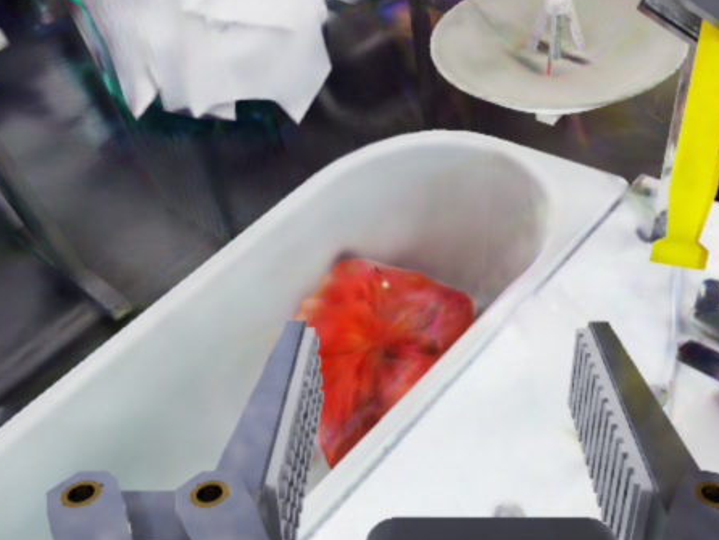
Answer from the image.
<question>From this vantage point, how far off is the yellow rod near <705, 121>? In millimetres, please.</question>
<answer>177 millimetres</answer>
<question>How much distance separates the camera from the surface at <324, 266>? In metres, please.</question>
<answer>0.924 metres</answer>
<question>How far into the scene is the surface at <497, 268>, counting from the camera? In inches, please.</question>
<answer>36.9 inches</answer>
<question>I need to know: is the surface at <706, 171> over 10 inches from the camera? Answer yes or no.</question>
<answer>No</answer>
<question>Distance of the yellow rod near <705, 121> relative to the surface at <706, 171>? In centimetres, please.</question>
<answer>1.2 centimetres</answer>
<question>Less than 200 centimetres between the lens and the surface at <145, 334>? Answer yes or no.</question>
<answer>Yes</answer>
